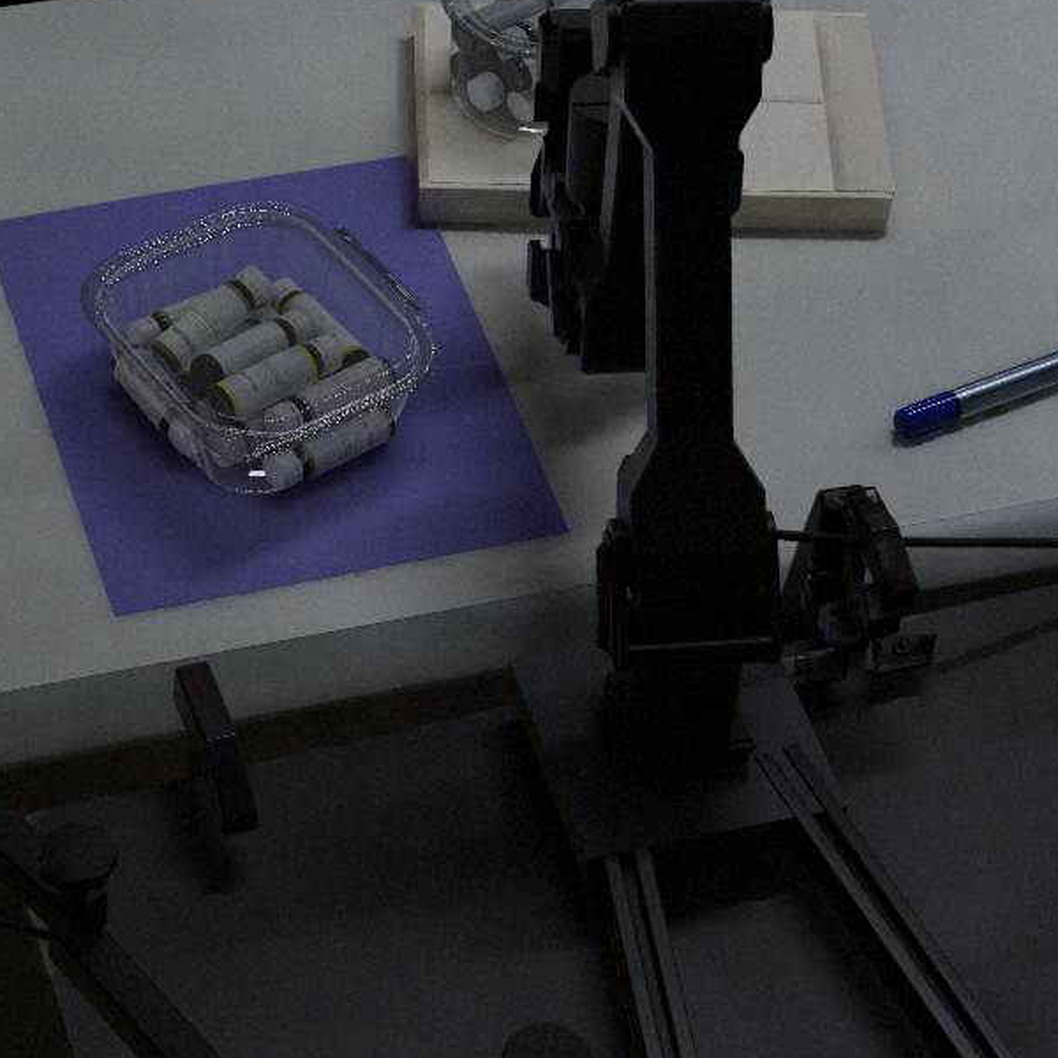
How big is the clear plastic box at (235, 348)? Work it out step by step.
Physical span ≈ 15.9 cm
Opposite edges: (153, 405), (375, 254)
Span in pixels = √((375 − 153)² + (405 − 254)²) = 268 px
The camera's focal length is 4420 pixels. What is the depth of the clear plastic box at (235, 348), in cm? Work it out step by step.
Distance = focal length × physical span / span in pixels = 4420 × 15.9 / 268 = 262.2 cm
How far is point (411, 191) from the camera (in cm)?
267.5
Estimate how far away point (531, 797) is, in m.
2.31
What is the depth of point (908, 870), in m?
2.29
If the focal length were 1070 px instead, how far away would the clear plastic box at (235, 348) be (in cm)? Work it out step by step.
Distance = focal length × physical span / span in pixels = 1070 × 15.9 / 268 = 63.5 cm
